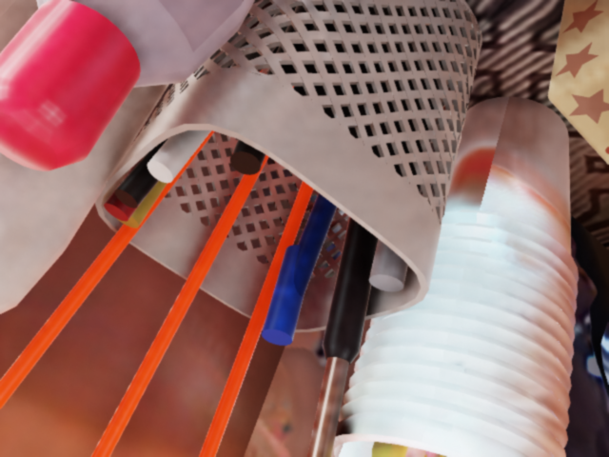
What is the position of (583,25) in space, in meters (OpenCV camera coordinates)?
(0.084, -0.061, 0.195)

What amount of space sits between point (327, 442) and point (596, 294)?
0.151 metres

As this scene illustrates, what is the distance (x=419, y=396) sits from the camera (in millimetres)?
191

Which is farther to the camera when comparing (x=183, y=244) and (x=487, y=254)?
(x=183, y=244)

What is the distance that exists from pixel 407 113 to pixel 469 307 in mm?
64

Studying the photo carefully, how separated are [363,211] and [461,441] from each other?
0.227 feet

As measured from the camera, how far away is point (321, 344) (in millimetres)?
280

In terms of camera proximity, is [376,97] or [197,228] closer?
[376,97]

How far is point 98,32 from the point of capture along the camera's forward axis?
0.451ft

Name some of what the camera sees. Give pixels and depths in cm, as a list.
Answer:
- blue pen (319, 221): 24.4 cm
- long orange rod (37, 347): 20.0 cm

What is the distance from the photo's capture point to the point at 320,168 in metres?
0.167

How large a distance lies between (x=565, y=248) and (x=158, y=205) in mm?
148

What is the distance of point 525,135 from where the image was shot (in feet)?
0.832

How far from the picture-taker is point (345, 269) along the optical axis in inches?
8.46

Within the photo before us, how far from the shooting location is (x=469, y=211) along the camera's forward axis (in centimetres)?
22.8

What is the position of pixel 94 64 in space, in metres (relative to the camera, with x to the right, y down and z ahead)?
(-0.044, -0.034, 0.135)

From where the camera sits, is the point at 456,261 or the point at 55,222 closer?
the point at 55,222

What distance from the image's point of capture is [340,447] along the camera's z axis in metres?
0.222
